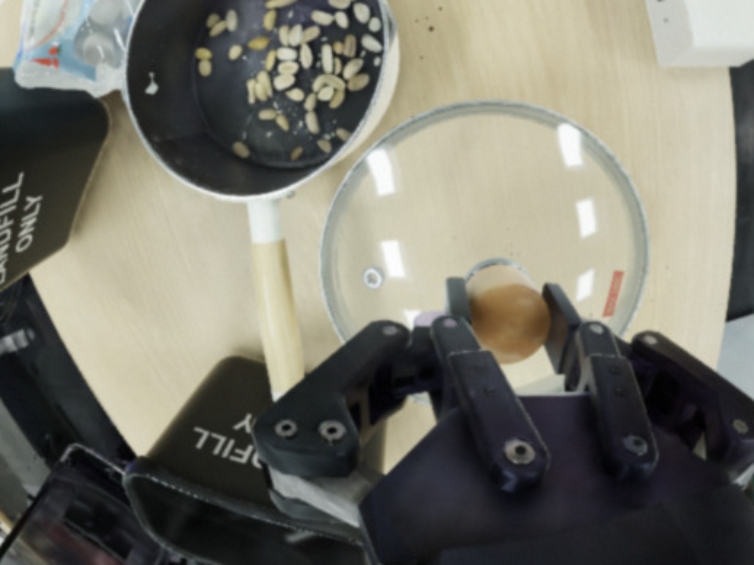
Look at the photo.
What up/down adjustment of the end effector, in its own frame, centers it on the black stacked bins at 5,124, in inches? Up 4.1 in.
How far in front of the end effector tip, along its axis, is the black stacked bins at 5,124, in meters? ~0.011 m.
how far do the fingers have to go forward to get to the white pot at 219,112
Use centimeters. ~13.3 cm.
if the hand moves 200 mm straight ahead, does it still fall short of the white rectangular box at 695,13 Nope.
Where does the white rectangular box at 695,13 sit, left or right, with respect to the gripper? Right.
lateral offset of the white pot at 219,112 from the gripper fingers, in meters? Left 0.188 m.
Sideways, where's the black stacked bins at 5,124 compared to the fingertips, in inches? Left 11.3 in.
